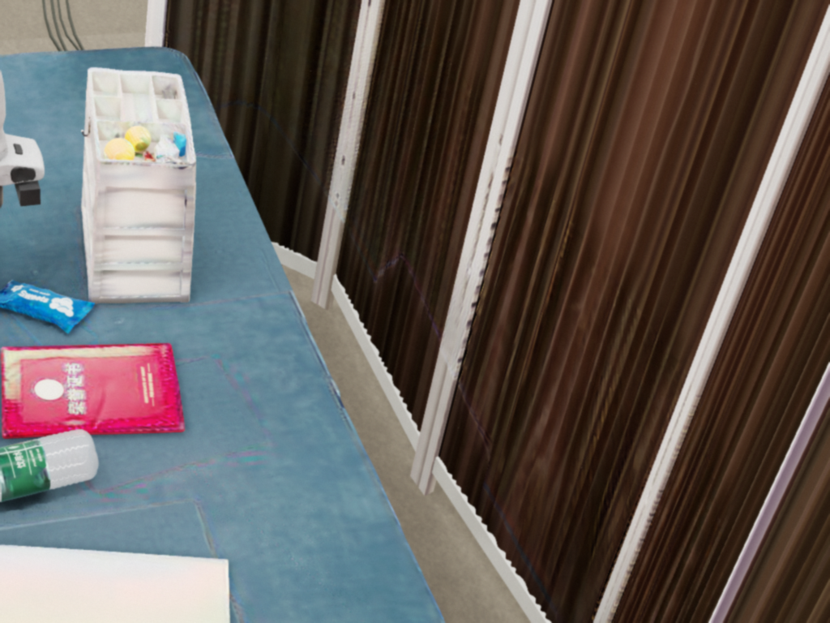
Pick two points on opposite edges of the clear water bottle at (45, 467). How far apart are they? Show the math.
Physical size: about 6.3 cm
Edges: (38, 438), (51, 489)
Apparent size = sqrt((51 - 38)^2 + (489 - 438)^2) = 53 px
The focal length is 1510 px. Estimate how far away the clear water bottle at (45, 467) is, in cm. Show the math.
Distance from the camera = focal length * physical size / apparent size = 1510 * 6.3 / 53 = 179.5 cm
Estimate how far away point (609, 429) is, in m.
2.27
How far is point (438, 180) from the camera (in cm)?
260.9
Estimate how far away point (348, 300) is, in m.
3.10
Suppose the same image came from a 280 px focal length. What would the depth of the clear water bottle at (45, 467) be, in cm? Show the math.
Distance from the camera = focal length * physical size / apparent size = 280 * 6.3 / 53 = 33.3 cm
